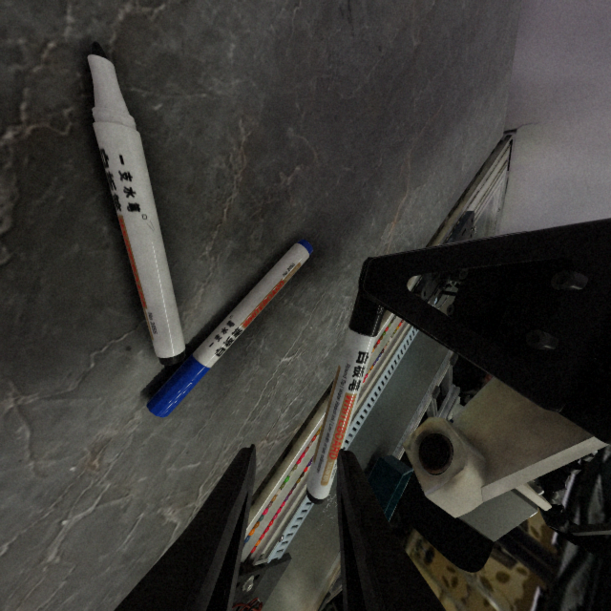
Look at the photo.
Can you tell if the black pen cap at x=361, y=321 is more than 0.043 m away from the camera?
yes
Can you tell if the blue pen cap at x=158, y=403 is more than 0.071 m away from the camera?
yes
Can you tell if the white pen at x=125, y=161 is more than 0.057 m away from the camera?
yes
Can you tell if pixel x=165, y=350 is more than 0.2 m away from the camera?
no
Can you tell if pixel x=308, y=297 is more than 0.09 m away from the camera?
yes
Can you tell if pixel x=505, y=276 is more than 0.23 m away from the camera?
no
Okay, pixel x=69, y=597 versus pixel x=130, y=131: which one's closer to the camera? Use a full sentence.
In the comparison between pixel x=69, y=597 and pixel x=130, y=131, the closer to the camera is pixel x=130, y=131.
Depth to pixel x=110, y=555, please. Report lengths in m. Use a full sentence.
Relative to the camera, pixel x=110, y=555 sits at a depth of 0.137 m.
